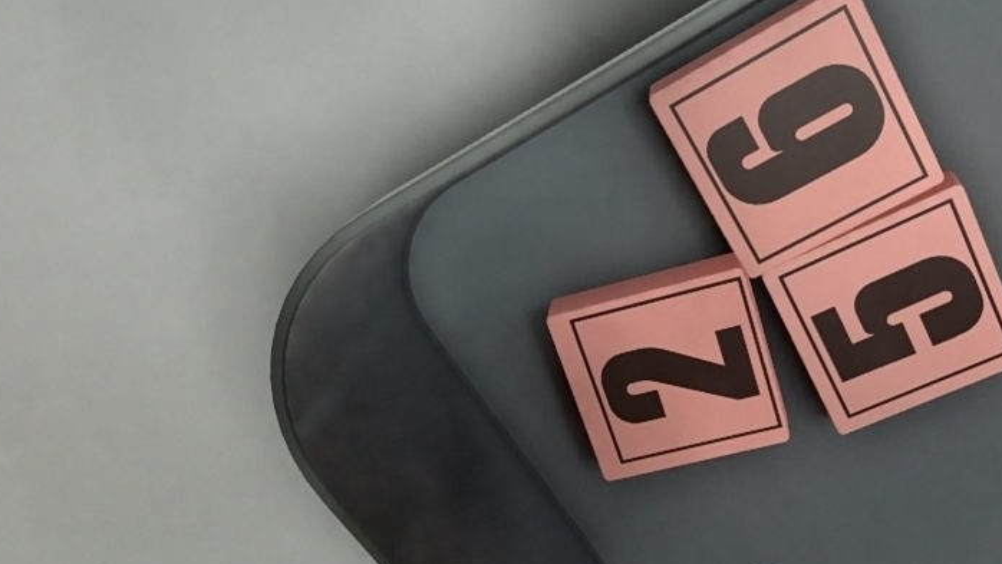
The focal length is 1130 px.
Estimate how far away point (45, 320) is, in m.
0.182
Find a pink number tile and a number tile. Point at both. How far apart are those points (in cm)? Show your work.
Pink number tile: at (689, 383), depth ≈ 17.0 cm
Number tile: at (929, 283), depth ≈ 16.1 cm
Offset across the image ≈ 3.6 cm
Depth offset = 17.0 − 16.1 = 0.9 cm
Straight-line distance = √(offset across the image² + depth offset²) = √(3.6² + 0.9²) = 3.7 cm
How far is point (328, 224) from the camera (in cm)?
17.3
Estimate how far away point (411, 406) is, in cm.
16.7
